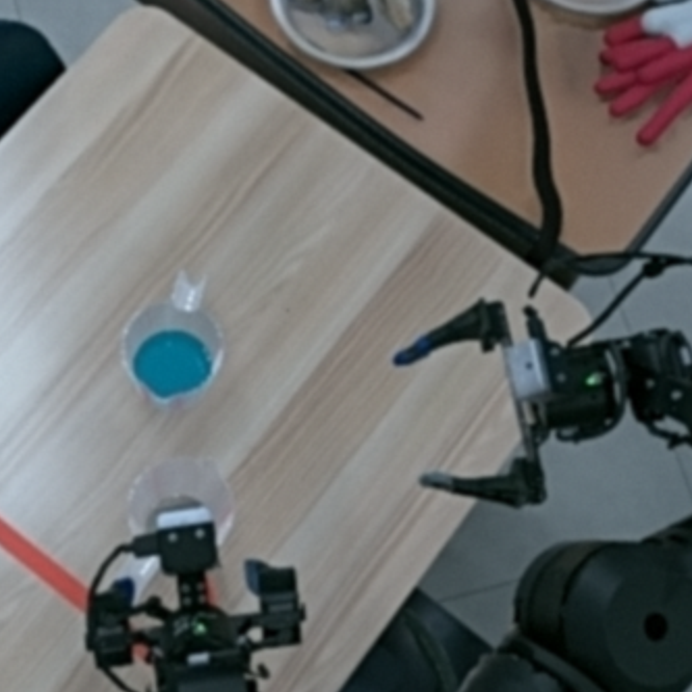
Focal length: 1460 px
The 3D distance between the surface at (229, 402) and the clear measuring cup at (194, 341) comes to 0.07 m.
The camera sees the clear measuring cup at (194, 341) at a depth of 1.40 m.
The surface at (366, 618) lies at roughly 1.36 m from the camera.
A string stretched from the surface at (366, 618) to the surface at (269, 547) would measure 0.11 m.
